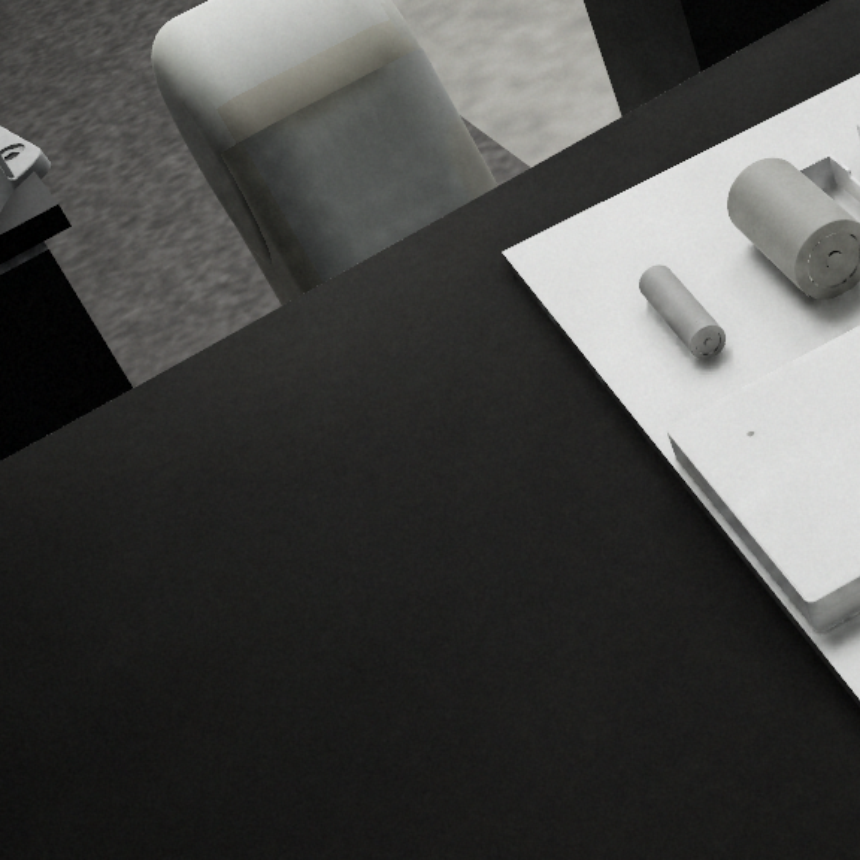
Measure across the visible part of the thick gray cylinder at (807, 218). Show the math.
Real span ≈ 3.2 cm
Endpoints: (770, 259), (828, 196)
Span in pixels = √((828 − 770)² + (259 − 196)²) = 86 px
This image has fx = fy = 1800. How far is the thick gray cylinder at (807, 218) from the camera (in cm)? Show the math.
Distance = focal length × real span / span in pixels = 1800 × 3.2 / 86 = 67.0 cm
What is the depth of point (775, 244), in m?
0.669
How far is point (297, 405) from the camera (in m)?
0.722
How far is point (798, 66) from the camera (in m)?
0.818
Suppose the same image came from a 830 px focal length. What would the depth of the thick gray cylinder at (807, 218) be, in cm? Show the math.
Distance = focal length × real span / span in pixels = 830 × 3.2 / 86 = 30.9 cm
